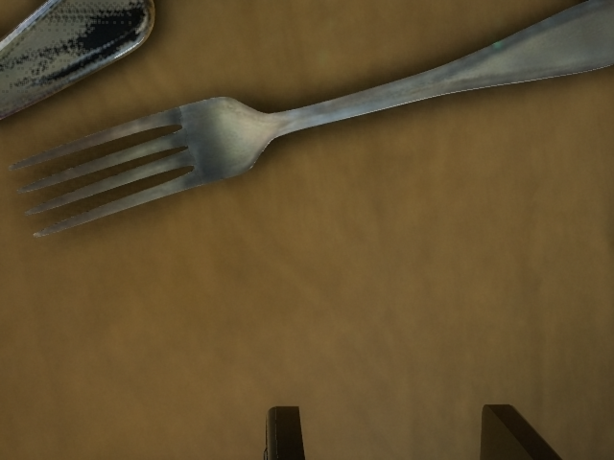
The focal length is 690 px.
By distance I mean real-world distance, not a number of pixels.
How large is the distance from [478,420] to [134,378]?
0.130 m

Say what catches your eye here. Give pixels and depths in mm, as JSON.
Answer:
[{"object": "silver fork", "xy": [220, 150], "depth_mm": 223}]

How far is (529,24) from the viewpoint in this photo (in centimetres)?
23.6

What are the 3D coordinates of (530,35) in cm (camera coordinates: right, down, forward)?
(7.4, -6.4, 23.0)

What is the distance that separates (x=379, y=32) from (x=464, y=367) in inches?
4.96

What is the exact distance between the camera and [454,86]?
22.6 cm

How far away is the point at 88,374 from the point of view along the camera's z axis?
0.234 metres

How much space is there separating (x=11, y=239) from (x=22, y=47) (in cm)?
6.0

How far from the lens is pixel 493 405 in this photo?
0.162 metres

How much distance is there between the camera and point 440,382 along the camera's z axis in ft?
0.850

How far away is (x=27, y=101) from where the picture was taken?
208 mm

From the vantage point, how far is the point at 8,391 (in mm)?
230

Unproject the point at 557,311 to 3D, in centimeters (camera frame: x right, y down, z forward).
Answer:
(9.5, 3.1, 26.2)

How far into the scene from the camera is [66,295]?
227mm

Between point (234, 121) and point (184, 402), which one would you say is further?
point (184, 402)

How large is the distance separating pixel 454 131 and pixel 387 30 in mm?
42

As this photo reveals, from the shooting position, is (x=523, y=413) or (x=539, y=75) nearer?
(x=539, y=75)

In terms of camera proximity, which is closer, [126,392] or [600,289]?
[126,392]
